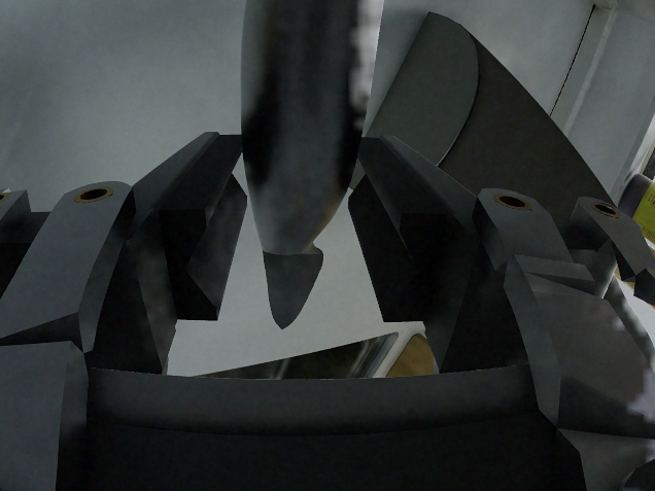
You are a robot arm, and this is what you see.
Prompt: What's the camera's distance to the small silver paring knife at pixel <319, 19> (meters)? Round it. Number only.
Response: 0.06

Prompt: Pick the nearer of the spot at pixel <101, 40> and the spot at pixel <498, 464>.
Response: spot at pixel <498, 464>

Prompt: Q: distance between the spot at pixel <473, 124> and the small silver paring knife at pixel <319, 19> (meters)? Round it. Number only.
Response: 0.22

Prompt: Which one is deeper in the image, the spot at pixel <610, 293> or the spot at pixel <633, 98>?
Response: spot at pixel <633, 98>

